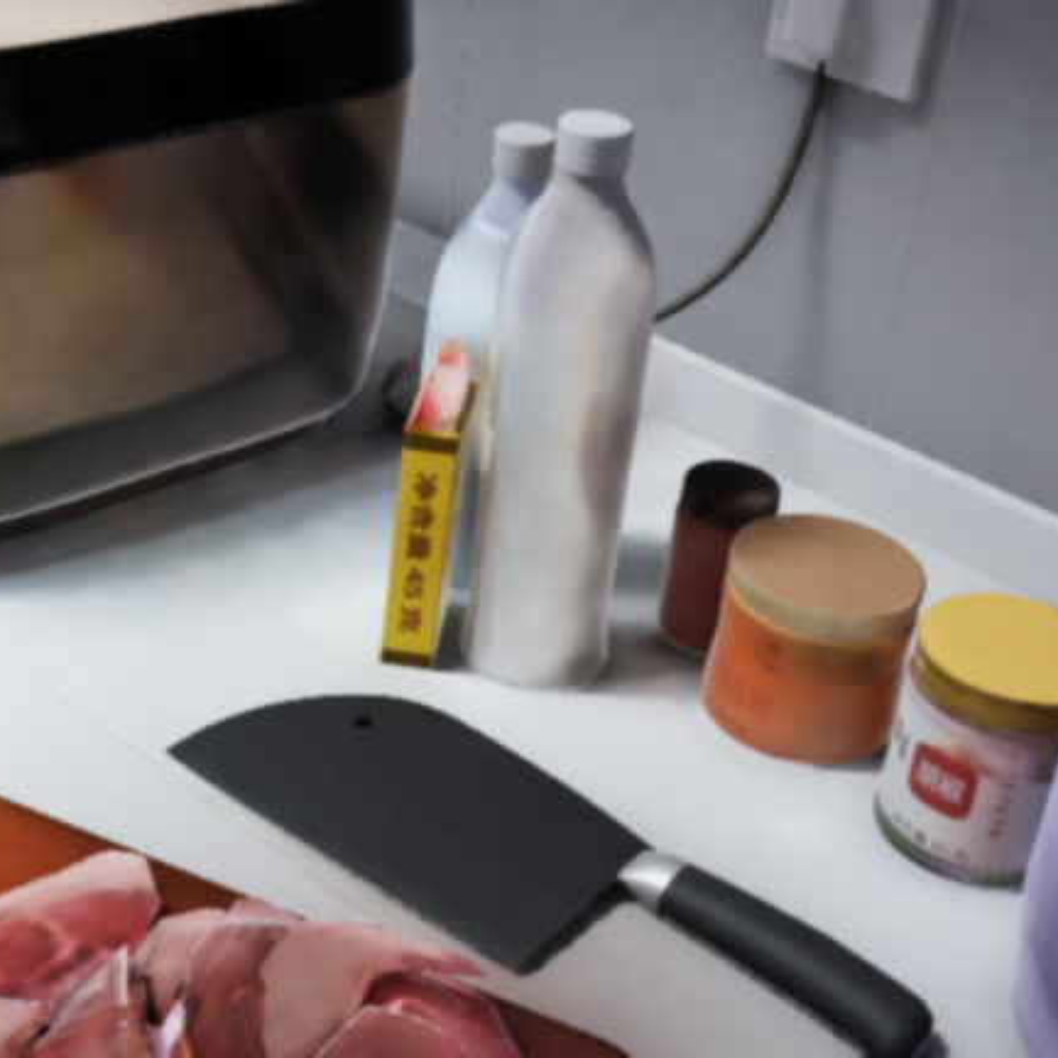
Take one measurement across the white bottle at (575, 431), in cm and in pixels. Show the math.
Real span ≈ 6.3 cm
Edges: (485, 420), (636, 439)
Span in the image = sqrt((636 - 485)^2 + (439 - 420)^2) = 152 px
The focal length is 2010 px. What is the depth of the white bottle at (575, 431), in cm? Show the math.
Distance = focal length * real span / span in the image = 2010 * 6.3 / 152 = 83.3 cm
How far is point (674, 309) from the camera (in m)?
1.001
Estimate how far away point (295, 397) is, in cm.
99.5
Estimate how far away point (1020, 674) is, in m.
0.768
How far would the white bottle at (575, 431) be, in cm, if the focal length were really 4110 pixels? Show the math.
Distance = focal length * real span / span in the image = 4110 * 6.3 / 152 = 170.3 cm
